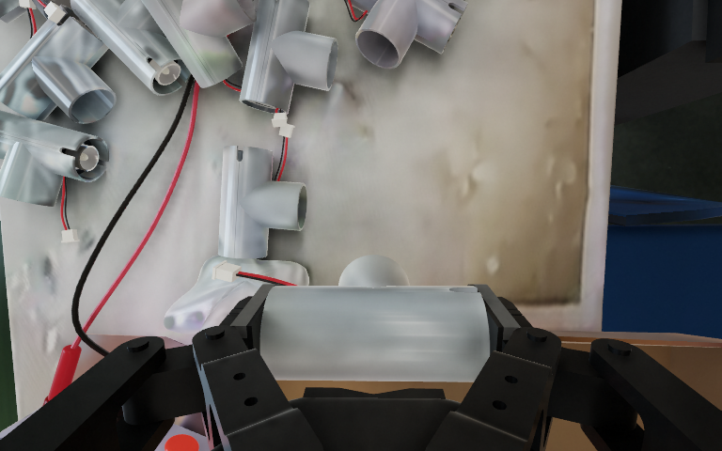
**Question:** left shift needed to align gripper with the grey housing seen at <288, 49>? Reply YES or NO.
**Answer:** YES

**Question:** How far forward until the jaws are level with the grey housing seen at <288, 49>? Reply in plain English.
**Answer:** The grey housing seen at <288, 49> is 110 mm ahead.

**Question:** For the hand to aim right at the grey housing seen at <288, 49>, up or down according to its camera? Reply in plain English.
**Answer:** Move up in the image.

